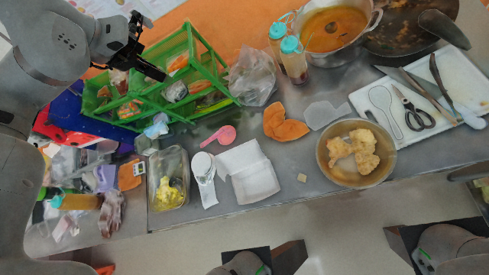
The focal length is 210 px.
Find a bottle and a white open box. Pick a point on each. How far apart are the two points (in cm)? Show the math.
Bottle: pixel (89, 202), depth ≈ 116.5 cm
White open box: pixel (264, 183), depth ≈ 85.5 cm
Offset across the image ≈ 94.0 cm
Depth offset = 116.5 − 85.5 = 31.0 cm
Straight-line distance = √(offset across the image² + depth offset²) = √(94.0² + 31.0²) = 99.0 cm
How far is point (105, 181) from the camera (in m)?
1.190
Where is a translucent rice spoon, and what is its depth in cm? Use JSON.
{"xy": [381, 101], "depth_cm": 75.3}
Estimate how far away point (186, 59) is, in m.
0.720
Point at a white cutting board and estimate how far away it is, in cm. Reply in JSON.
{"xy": [363, 105], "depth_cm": 77.8}
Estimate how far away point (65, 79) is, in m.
0.386
